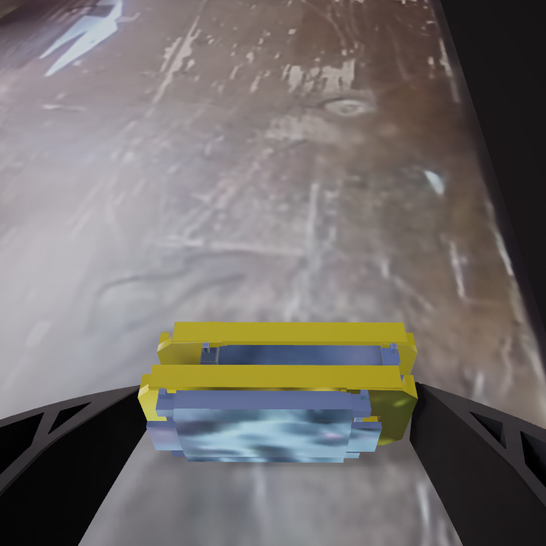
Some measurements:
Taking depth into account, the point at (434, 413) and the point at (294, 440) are three centimetres apart.
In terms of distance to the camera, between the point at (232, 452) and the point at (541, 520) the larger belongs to the point at (232, 452).
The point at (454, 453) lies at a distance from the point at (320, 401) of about three centimetres.
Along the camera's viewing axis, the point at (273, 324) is twelve centimetres out.
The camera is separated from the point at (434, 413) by eleven centimetres.
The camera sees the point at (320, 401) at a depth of eleven centimetres.
